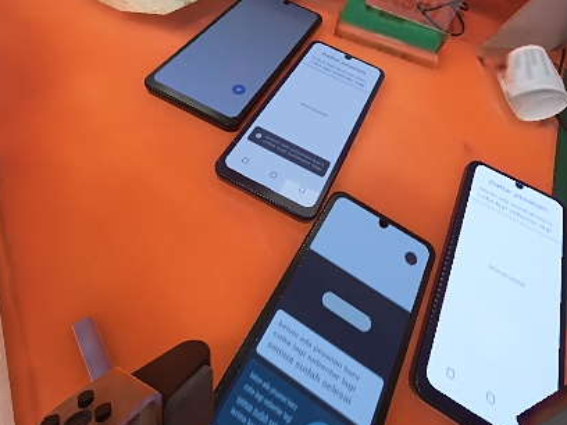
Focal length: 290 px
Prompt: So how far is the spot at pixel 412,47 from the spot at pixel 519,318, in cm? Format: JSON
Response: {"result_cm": 23.9}

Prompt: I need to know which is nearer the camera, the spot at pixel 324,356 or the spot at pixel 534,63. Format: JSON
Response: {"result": "spot at pixel 324,356"}

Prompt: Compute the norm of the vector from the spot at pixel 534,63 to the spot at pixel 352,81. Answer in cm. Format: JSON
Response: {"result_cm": 16.6}

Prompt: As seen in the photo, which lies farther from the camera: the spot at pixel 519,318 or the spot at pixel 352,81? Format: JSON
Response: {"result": "spot at pixel 352,81"}

